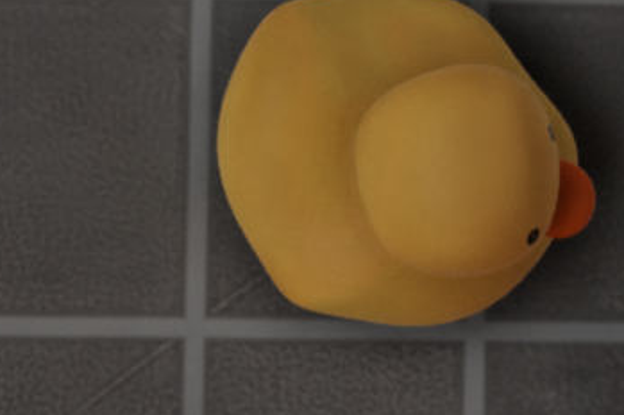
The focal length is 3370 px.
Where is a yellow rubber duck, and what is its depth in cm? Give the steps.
Pixel: (404, 215)
Edges: (272, 10), (496, 301)
Apparent size = √((496 - 272)² + (301 - 10)²) = 367 px
Real size ≈ 5.0 cm
Depth = focal length × real size / apparent size = 3370 × 5.0 / 367 = 45.9 cm
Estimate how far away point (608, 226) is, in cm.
47.2
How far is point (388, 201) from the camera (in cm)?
43.4
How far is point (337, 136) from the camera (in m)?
0.45
